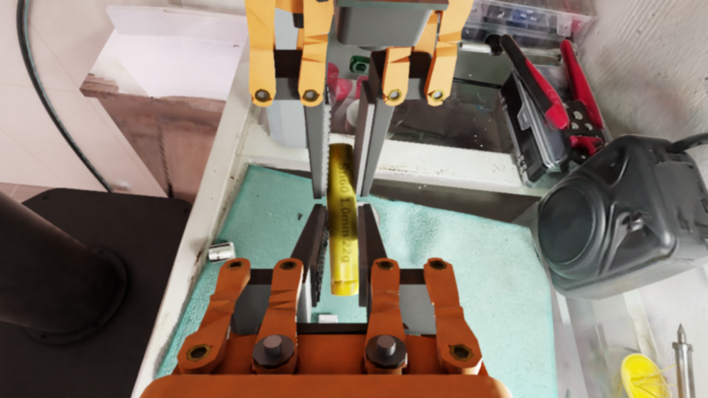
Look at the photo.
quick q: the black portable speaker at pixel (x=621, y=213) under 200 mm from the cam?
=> No.
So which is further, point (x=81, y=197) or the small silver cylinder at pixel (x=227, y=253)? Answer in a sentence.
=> Comparing point (x=81, y=197) with the small silver cylinder at pixel (x=227, y=253), the object at greater depth is point (x=81, y=197).
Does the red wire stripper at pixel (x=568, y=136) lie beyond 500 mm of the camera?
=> No.
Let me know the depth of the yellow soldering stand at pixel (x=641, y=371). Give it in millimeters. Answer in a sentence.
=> The yellow soldering stand at pixel (x=641, y=371) appears at a camera distance of 319 mm.
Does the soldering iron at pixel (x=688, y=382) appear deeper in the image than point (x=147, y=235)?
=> No.
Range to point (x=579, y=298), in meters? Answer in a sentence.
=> Measured from the camera, point (x=579, y=298) is 0.342 m away.
